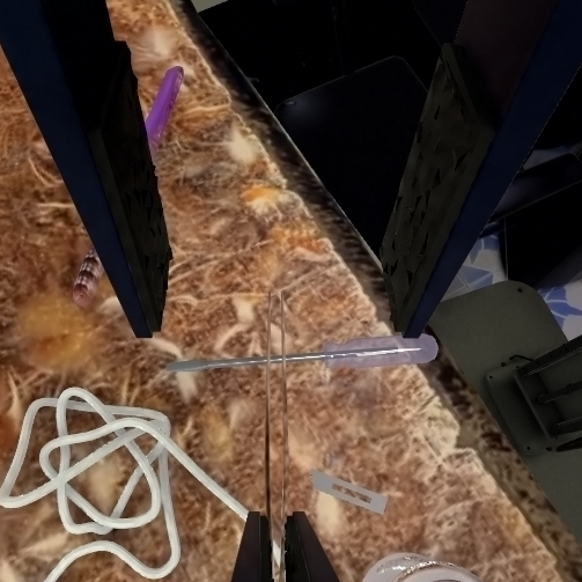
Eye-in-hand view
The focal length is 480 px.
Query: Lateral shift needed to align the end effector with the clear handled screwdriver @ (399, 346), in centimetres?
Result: Measured left/right from the fingertips, the clear handled screwdriver @ (399, 346) sits 7.0 centimetres right.
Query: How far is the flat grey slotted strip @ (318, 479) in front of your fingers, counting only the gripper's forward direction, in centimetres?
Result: The axial distance from the jaws to the flat grey slotted strip @ (318, 479) is 10.3 centimetres.
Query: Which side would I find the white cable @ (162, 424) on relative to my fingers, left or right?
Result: With the gripper as reference, the white cable @ (162, 424) sits to the left.
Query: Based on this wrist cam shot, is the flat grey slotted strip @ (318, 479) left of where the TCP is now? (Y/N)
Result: N
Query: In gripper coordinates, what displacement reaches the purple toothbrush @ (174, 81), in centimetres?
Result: The TCP reaches the purple toothbrush @ (174, 81) after a tool-frame translation of 6.3 centimetres left, 25.6 centimetres up and 16.1 centimetres forward.
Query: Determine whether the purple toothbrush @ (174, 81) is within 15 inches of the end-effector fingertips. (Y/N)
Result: Y
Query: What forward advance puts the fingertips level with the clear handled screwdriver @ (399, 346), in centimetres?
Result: To be level with the clear handled screwdriver @ (399, 346), the gripper must still advance 10.6 centimetres.
